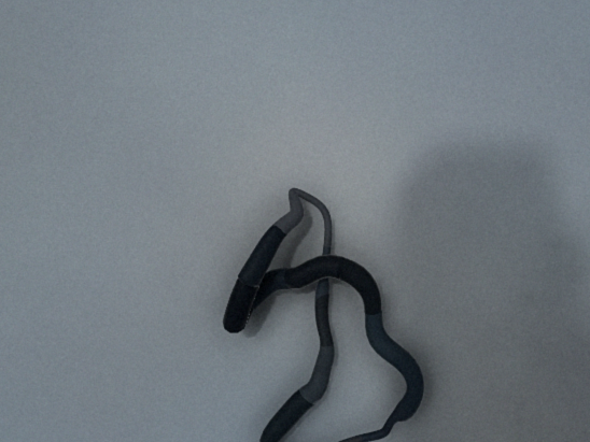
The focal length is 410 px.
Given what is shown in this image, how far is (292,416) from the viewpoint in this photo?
0.107 m

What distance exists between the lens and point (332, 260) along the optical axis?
4.11 inches

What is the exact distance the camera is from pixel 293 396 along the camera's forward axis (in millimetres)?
109

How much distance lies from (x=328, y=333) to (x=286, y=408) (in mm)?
22

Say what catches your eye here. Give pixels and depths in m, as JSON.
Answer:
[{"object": "black cord bracelet", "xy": [248, 284], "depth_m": 0.105}]

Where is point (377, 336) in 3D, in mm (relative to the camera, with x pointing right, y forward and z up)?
(21, 105, -31)

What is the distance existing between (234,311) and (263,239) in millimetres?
19

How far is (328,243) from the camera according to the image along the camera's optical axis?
0.112 m

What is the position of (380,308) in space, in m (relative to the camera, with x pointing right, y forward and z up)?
(0.022, 0.105, -0.023)

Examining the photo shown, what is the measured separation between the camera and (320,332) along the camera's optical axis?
109 mm

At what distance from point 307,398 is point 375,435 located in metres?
0.021

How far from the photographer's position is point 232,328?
4.25 inches

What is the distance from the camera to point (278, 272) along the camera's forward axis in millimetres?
111

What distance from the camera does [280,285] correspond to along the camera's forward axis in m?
0.111
